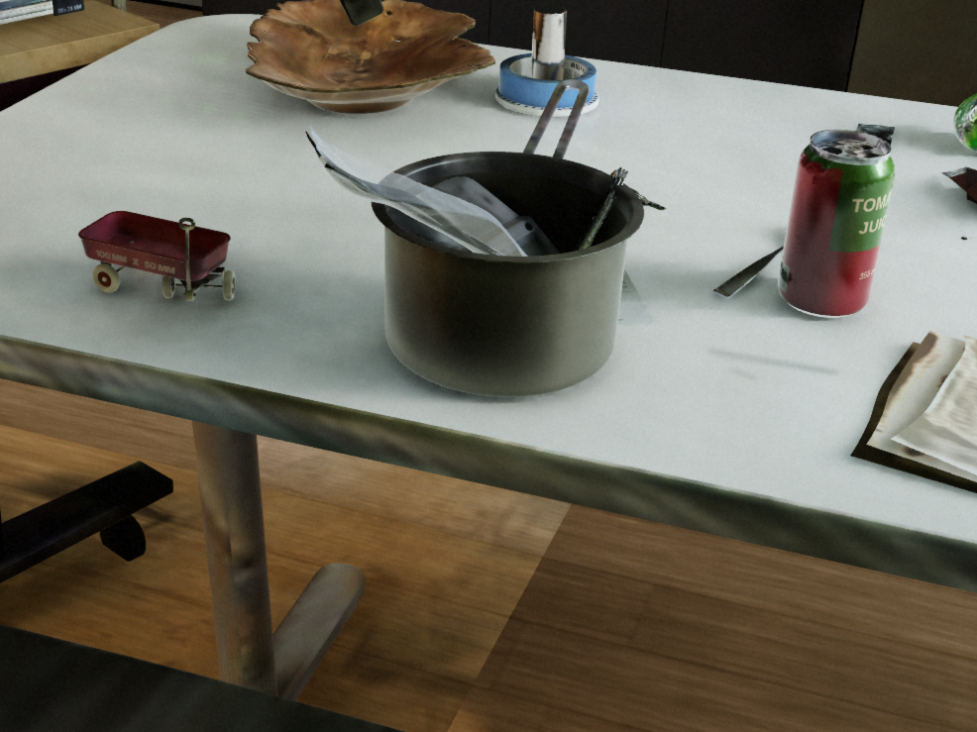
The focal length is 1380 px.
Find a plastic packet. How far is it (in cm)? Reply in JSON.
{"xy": [475, 220], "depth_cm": 84.2}
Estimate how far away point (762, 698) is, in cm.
168.5
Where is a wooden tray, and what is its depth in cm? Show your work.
Location: (434, 55)
Edge pixels: (247, 52), (495, 59)
Size in pixels = √((495 − 247)² + (59 − 52)²) = 248 px
Real size ≈ 24.0 cm
Distance from the camera = focal length × real size / size in pixels = 1380 × 24.0 / 248 = 133.5 cm
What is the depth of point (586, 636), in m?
1.772
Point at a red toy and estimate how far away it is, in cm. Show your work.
Location: (146, 237)
Edge pixels: (83, 248), (223, 263)
Size in pixels = √((223 − 83)² + (263 − 248)²) = 141 px
Real size ≈ 9.9 cm
Distance from the camera = focal length × real size / size in pixels = 1380 × 9.9 / 141 = 96.9 cm
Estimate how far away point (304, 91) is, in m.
1.225
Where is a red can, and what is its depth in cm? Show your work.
Location: (821, 286)
Edge pixels: (816, 315), (853, 130)
Size in pixels = √((853 − 816)² + (315 − 130)²) = 189 px
Real size ≈ 13.3 cm
Distance from the camera = focal length × real size / size in pixels = 1380 × 13.3 / 189 = 97.1 cm
